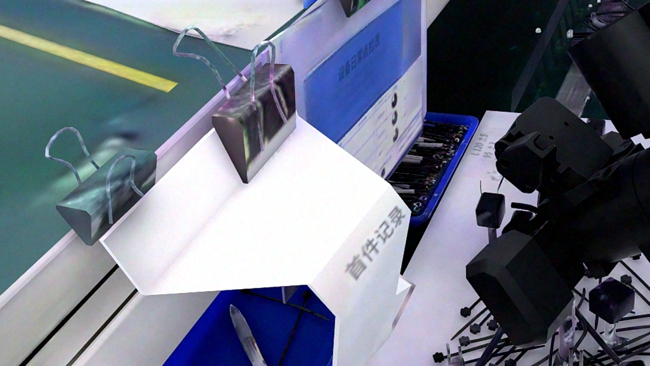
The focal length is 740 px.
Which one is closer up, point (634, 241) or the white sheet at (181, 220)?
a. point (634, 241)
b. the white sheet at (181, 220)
b
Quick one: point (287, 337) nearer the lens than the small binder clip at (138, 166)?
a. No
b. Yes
a
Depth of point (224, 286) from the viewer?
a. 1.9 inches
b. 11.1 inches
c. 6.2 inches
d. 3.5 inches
b
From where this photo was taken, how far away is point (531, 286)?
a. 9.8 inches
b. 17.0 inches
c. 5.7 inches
b
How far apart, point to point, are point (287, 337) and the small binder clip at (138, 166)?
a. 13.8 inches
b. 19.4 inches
b
